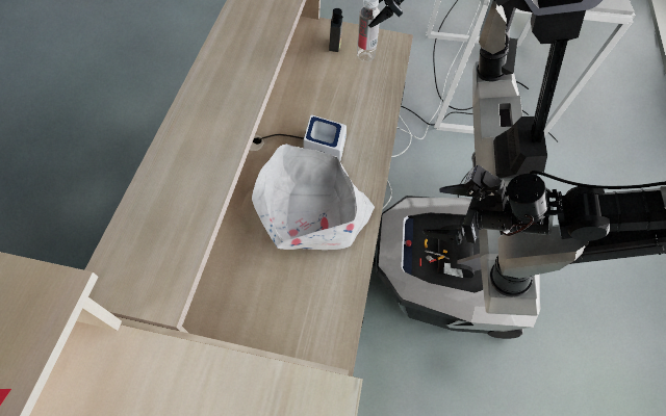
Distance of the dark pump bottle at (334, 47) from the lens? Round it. Approximately 5 ft
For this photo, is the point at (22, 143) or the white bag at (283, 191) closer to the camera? The white bag at (283, 191)
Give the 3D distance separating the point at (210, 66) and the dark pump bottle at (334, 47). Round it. Approximately 2 ft
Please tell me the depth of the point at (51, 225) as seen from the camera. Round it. Approximately 6 ft
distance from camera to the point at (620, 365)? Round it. Approximately 6 ft
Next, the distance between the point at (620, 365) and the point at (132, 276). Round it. Approximately 6 ft
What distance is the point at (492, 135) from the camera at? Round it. Approximately 4 ft
